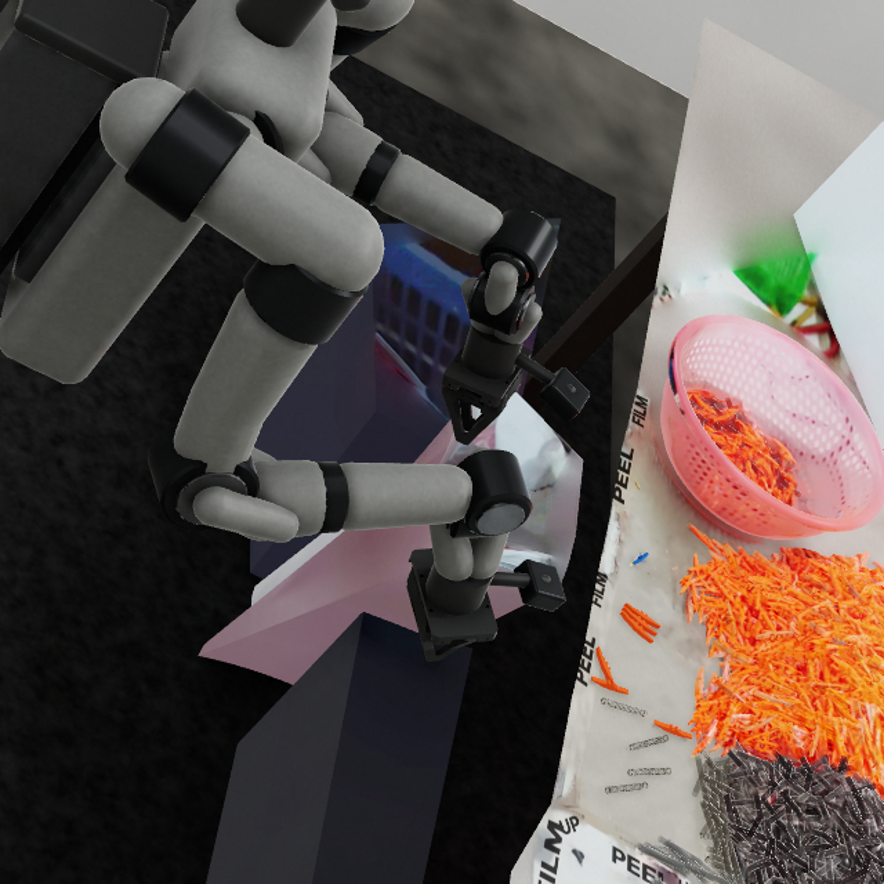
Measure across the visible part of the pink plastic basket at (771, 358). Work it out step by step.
Real span ~ 30.7 cm
Opposite edges: (671, 342), (858, 528)
Span in the image = sqrt((858 - 671)**2 + (528 - 342)**2) = 264 px
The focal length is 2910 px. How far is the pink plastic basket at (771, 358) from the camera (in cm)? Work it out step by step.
Distance from the camera = focal length * real span / span in the image = 2910 * 30.7 / 264 = 338.4 cm
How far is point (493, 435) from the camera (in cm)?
357.5
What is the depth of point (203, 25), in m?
2.48
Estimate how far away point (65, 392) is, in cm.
400.9
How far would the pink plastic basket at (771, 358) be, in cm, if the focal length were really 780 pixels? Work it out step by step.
Distance from the camera = focal length * real span / span in the image = 780 * 30.7 / 264 = 90.7 cm
